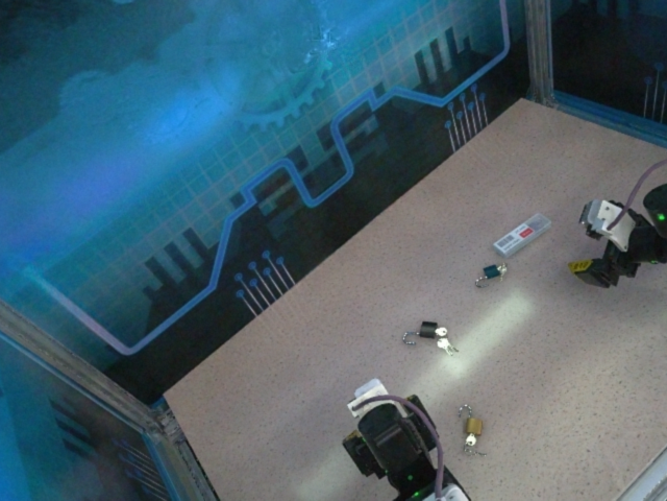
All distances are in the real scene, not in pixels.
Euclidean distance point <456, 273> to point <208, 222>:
49.7 cm
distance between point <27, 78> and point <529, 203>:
94.1 cm
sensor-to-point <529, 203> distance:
115.9 cm
